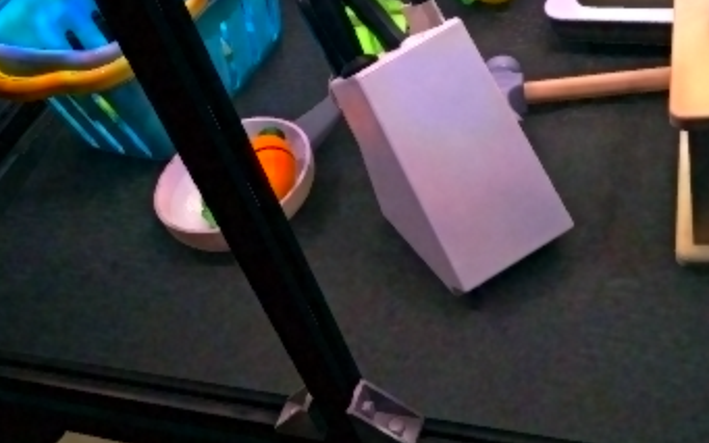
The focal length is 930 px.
point (574, 181) depth from viewpoint	23.4 in
measured distance point (574, 181) to the white knife block located at (468, 163)	4.2 in
the toy knife located at (429, 13) depth value	20.7 in
distance camera to the white knife block located at (468, 163)	20.5 in
farther from viewpoint point (136, 194) vs point (186, 25)	Point (136, 194)
